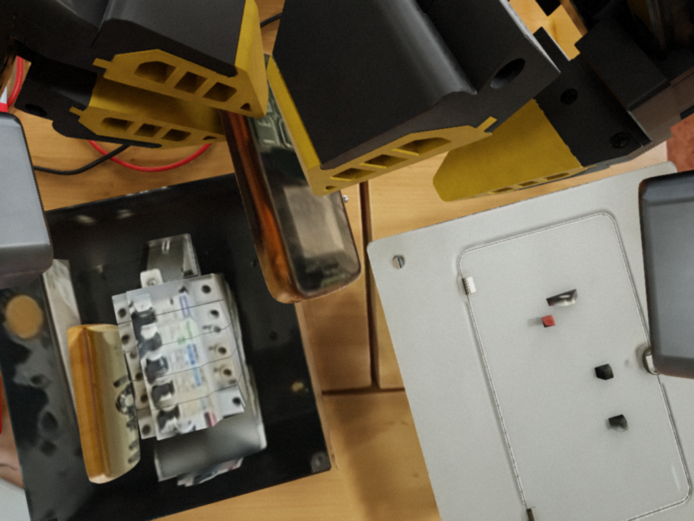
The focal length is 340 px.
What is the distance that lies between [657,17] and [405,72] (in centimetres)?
4.9

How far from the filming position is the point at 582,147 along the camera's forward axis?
132 millimetres

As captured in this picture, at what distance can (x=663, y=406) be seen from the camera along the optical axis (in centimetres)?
25.1

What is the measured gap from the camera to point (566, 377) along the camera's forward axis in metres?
0.247

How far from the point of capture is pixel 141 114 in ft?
0.426

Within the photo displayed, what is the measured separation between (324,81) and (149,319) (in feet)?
0.794

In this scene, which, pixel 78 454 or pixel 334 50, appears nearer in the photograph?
pixel 334 50

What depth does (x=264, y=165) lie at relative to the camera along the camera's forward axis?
0.494ft

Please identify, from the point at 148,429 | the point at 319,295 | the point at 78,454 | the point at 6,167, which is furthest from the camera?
the point at 78,454

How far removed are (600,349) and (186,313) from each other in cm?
30.7

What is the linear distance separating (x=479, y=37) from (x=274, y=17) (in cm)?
33.6

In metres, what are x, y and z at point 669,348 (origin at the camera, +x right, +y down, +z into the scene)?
(0.063, 0.017, 0.066)

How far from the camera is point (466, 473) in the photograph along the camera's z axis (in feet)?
0.788

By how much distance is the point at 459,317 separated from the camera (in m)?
0.243

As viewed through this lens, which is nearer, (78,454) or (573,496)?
(573,496)

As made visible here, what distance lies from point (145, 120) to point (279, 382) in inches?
9.60

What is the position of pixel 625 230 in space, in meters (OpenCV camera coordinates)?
(0.208, -0.022, 0.253)

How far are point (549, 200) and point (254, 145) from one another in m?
0.216

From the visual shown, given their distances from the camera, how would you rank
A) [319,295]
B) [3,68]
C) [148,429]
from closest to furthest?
1. [3,68]
2. [319,295]
3. [148,429]

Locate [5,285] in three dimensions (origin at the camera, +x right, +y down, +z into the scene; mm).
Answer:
(-97, 7, 97)

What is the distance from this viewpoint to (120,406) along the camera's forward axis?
279 millimetres

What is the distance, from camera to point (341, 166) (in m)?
0.085

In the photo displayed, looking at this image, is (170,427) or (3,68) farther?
(170,427)
